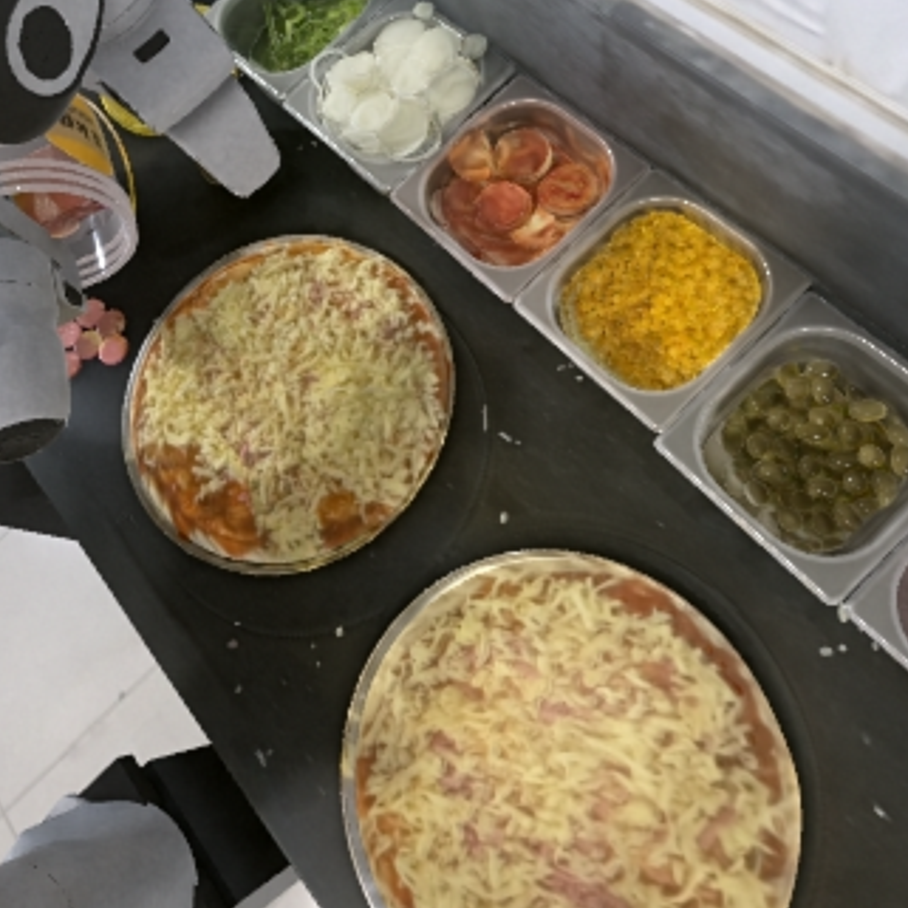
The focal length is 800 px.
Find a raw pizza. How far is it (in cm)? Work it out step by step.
Pixel: (640, 861)
Opposite edges: (382, 901), (769, 708)
Size in the image = sqrt((769 - 382)^2 + (901 - 708)^2) = 432 px
Physical size: about 33.7 cm
Distance = focal length * physical size / size in the image = 800 * 33.7 / 432 = 62.4 cm
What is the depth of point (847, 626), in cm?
63.1
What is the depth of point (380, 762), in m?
0.658
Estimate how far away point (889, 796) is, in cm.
58.8
